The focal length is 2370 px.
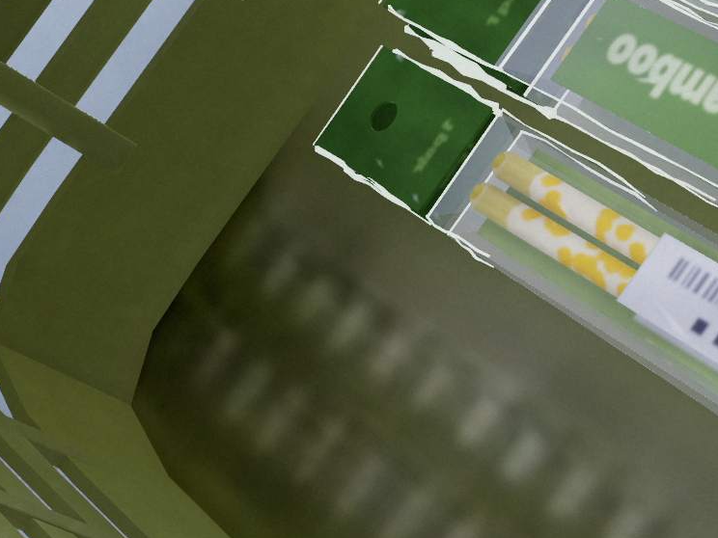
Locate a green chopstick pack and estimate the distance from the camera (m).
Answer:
[681,77], 0.400 m

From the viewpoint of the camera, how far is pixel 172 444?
467 mm

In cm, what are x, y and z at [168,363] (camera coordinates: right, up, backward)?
(-3.8, -1.9, -47.9)

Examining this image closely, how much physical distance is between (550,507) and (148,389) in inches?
4.25

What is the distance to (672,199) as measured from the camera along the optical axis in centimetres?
41.8

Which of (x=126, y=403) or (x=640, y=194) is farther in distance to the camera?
(x=126, y=403)

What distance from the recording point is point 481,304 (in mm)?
435

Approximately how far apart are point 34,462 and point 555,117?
4.53 inches

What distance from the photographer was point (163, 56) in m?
0.469

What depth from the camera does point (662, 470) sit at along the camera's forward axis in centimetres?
39.3

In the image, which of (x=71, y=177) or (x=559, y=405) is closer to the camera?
(x=559, y=405)

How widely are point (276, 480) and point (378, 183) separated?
6.0cm

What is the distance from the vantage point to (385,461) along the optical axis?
43.1 centimetres

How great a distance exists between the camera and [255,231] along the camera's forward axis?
1.578 feet

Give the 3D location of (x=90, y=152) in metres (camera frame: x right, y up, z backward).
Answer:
(-0.053, 0.023, -0.467)

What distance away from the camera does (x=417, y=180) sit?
0.445m

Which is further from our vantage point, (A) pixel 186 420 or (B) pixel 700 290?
(A) pixel 186 420
